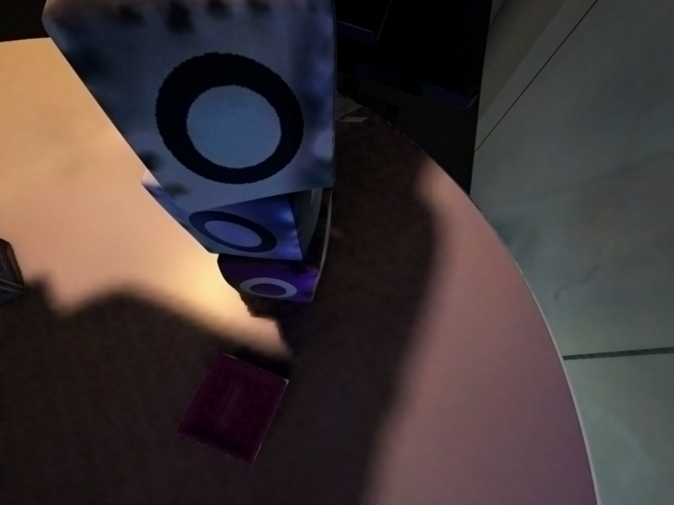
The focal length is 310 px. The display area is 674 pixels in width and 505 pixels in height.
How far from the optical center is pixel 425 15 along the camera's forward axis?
0.525 metres

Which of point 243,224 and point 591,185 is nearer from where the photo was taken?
point 243,224

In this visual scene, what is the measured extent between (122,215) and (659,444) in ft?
2.915

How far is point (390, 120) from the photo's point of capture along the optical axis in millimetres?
1766

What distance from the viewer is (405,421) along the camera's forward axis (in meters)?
0.268

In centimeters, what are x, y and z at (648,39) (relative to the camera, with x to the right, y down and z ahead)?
(81.3, -55.7, 80.7)

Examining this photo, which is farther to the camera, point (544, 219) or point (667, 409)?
point (544, 219)

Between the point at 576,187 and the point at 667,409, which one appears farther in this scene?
the point at 576,187

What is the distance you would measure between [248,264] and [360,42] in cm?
43.2

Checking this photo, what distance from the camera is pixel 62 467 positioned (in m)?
0.229

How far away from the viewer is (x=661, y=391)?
0.557m

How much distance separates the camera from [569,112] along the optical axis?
104.0 centimetres

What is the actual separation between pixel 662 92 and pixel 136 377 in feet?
3.755

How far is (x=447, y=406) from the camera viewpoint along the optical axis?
276 millimetres

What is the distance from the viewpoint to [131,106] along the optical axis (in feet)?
0.337

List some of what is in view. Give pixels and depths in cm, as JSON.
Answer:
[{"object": "multicoloured patterned cube", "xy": [240, 275], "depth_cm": 23.6}, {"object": "pink block", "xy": [214, 422], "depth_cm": 20.6}]

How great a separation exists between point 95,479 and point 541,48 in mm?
1899

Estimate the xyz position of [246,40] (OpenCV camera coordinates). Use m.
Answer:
(-0.027, -0.064, 0.093)
